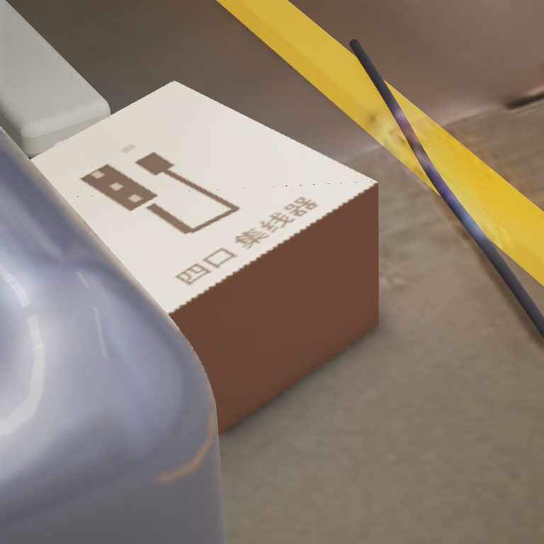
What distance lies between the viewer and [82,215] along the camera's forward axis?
43.97 inches

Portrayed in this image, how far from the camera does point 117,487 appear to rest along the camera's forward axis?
1.943 feet

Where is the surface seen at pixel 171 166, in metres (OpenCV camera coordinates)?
(-0.062, -0.064, 1.155)

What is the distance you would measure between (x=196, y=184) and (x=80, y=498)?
0.565 metres

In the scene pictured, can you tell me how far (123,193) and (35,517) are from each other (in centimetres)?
56.6

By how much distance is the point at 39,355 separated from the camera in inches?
22.94

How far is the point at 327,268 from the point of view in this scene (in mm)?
1132

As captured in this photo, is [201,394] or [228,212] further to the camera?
[228,212]

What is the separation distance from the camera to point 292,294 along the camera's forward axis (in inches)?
43.95

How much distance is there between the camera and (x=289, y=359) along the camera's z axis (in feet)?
3.744

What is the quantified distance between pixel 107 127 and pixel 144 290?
579 millimetres

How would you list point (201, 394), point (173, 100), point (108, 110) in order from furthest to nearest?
point (108, 110), point (173, 100), point (201, 394)

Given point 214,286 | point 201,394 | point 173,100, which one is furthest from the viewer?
point 173,100

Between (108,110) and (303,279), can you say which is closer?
(303,279)

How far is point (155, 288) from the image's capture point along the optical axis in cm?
105.7

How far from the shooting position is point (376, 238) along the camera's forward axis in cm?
115.6

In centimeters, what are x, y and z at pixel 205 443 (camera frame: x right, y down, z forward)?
(-2.2, 5.6, 61.8)

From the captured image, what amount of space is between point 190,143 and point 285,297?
0.420 ft

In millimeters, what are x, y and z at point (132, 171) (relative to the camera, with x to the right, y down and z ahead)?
(-85, -61, 1152)

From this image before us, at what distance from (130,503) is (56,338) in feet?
0.191

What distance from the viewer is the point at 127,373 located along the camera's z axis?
59.3cm

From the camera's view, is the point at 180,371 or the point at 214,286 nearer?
the point at 180,371

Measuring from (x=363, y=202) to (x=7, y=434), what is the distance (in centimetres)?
57.6
